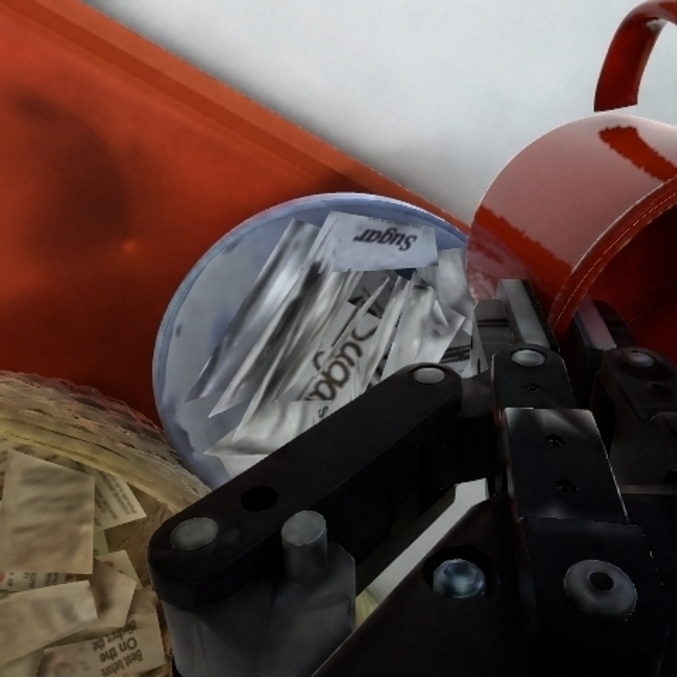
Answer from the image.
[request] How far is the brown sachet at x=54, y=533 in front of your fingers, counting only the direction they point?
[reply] 7.0 cm
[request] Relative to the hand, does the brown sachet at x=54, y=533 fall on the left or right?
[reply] left
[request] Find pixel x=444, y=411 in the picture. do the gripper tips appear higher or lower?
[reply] higher
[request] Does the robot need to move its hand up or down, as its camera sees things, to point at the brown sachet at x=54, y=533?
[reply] down
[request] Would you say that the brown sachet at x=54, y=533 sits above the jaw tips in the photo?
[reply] no
